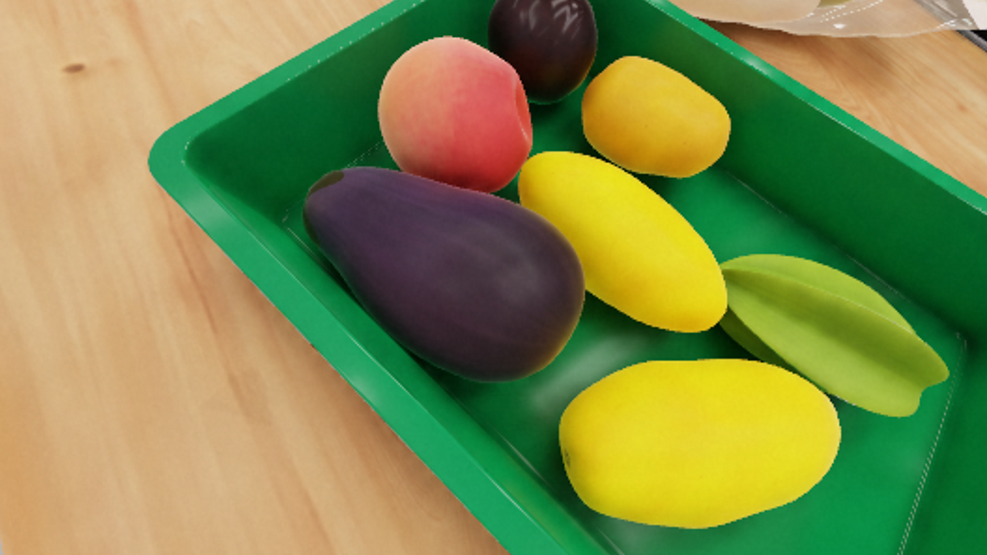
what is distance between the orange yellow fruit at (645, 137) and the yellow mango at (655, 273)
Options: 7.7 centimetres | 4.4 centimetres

7.7 centimetres

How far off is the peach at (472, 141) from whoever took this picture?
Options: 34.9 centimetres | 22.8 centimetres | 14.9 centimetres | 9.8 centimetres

14.9 centimetres

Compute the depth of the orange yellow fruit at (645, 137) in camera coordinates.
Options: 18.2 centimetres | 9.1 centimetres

18.2 centimetres

